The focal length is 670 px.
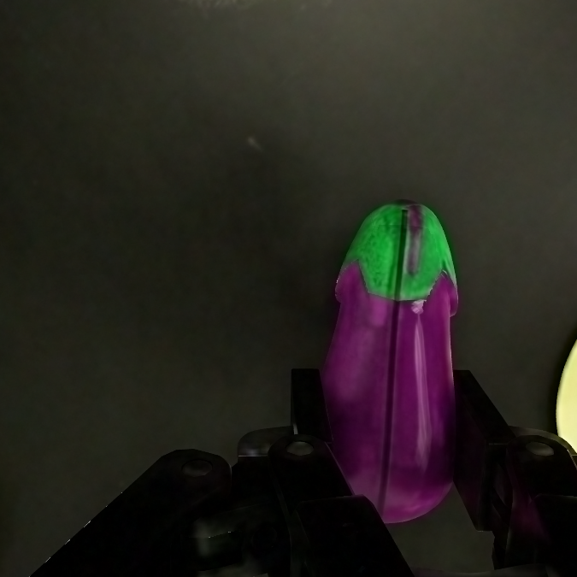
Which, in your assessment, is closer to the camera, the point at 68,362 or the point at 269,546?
the point at 269,546

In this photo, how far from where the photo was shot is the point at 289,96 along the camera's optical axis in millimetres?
181

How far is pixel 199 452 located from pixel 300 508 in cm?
2.9

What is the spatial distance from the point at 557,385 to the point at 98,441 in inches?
5.70

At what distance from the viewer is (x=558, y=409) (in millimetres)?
205

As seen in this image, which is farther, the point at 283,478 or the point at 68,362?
the point at 68,362

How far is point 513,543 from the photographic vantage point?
115 millimetres

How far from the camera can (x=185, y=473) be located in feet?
0.377

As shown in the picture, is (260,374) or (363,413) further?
(260,374)

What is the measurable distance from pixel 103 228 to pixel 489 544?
163 millimetres

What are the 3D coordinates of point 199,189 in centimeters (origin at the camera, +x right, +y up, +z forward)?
(-2.5, 2.8, 18.8)

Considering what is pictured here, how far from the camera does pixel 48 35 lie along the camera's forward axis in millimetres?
175

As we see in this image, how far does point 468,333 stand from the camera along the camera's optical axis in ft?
0.667

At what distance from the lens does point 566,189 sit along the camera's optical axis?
0.192 meters

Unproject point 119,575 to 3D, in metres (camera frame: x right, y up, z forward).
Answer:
(-0.023, -0.039, 0.091)

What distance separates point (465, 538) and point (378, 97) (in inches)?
5.79

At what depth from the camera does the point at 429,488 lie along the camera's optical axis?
0.150 meters

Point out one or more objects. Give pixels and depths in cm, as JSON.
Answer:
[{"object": "purple eggplant toy", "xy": [408, 477], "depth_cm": 14.7}]
